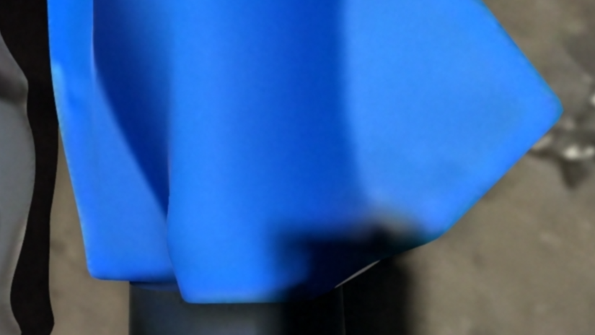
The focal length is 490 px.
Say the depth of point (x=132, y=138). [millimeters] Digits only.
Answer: 81
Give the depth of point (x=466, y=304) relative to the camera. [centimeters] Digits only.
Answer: 12.2
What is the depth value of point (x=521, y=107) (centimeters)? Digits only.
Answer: 7.8
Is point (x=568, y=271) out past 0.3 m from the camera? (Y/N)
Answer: N.
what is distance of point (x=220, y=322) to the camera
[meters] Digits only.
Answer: 0.077
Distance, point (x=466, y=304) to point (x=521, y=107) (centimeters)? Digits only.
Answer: 6.1
